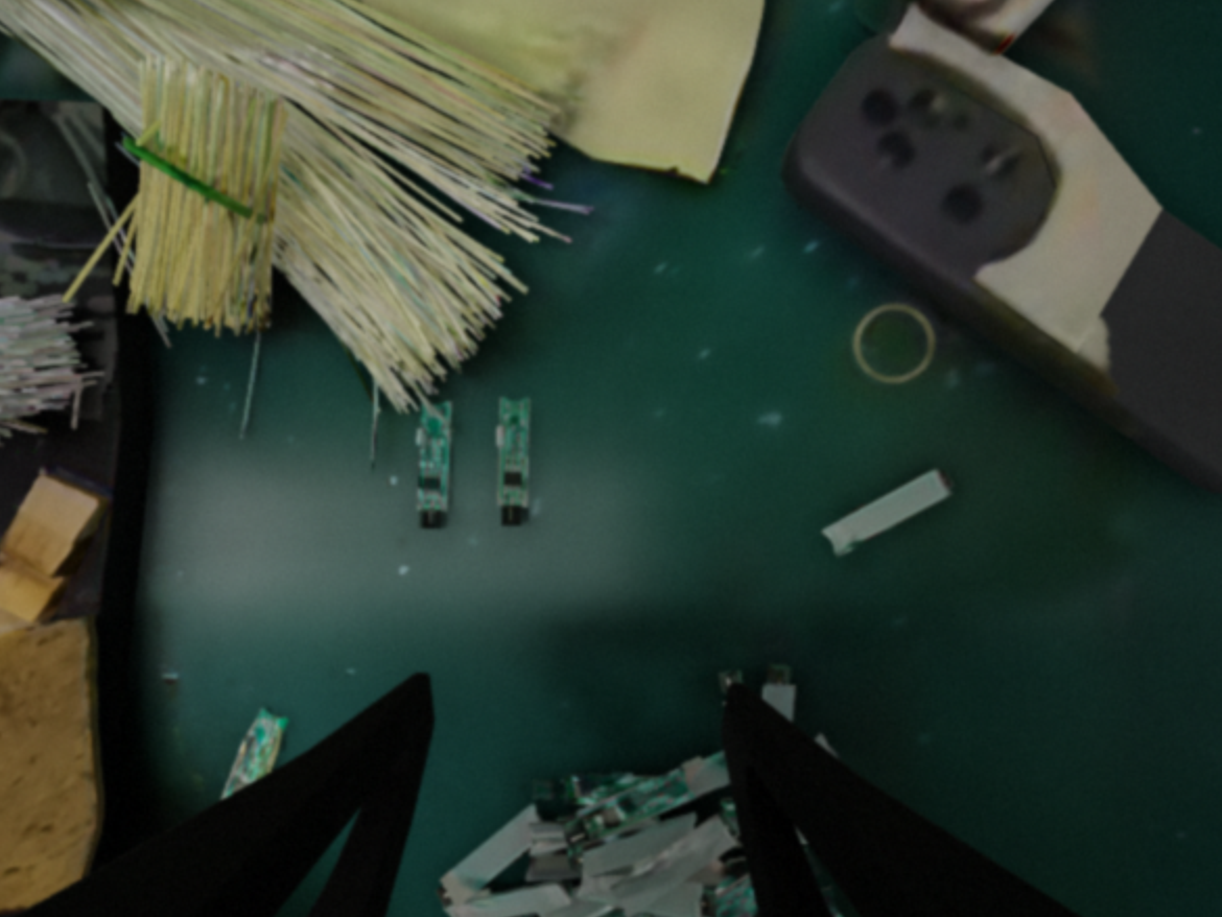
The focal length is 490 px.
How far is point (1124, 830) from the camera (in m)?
0.139
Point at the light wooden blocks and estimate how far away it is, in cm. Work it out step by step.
Location: (49, 514)
Edges: (33, 567), (75, 483)
Apparent size = √((75 − 33)² + (567 − 483)²) = 94 px
Actual size ≈ 2.3 cm
Distance from the camera = focal length × actual size / apparent size = 490 × 2.3 / 94 = 12.0 cm
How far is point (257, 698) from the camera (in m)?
0.145
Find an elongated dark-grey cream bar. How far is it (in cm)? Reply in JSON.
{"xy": [1049, 209], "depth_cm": 12.6}
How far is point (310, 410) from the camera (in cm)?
14.4
